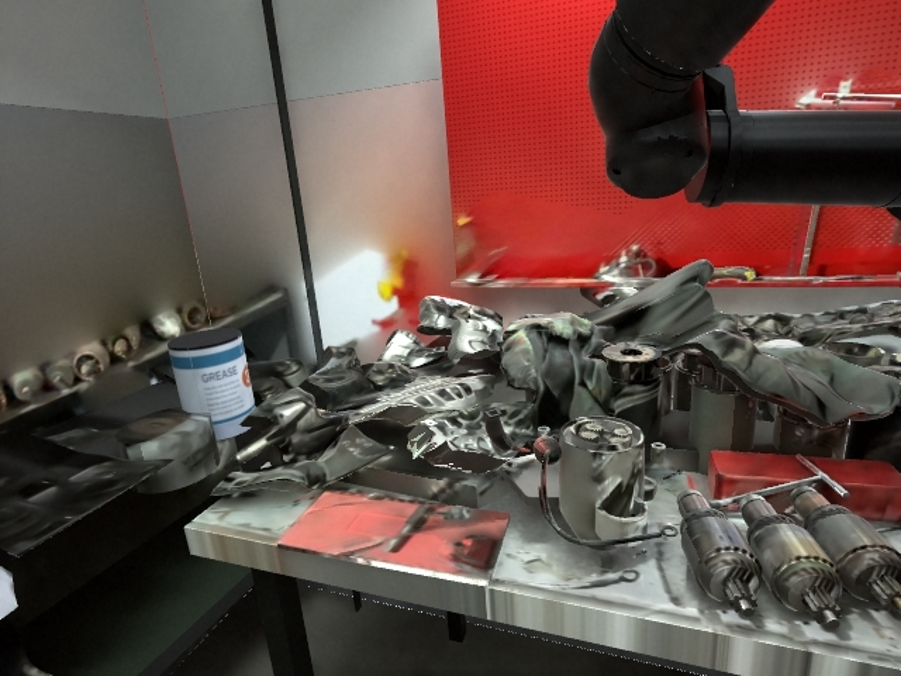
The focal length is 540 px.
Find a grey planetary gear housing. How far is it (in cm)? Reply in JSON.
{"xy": [611, 472], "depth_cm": 52.5}
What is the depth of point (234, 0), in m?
1.267
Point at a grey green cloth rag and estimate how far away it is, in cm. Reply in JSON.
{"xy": [669, 317], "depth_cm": 74.4}
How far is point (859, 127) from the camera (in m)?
0.418
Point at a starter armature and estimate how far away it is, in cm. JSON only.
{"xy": [725, 568], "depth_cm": 47.1}
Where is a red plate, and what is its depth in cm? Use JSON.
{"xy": [399, 530], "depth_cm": 62.1}
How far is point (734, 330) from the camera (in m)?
0.675
